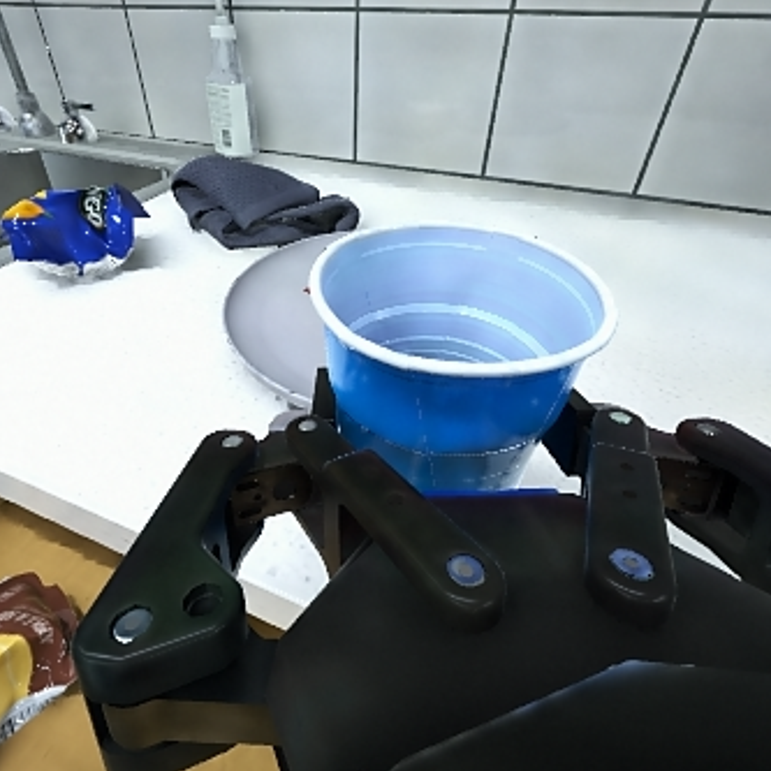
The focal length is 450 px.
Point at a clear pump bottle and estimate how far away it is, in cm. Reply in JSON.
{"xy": [230, 105], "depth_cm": 68.7}
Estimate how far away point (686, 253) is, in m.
0.481
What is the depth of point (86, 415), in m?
0.283
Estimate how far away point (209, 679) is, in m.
0.067
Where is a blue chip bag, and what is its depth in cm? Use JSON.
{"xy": [91, 235], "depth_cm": 41.1}
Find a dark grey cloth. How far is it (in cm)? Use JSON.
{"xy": [207, 174], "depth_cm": 48.8}
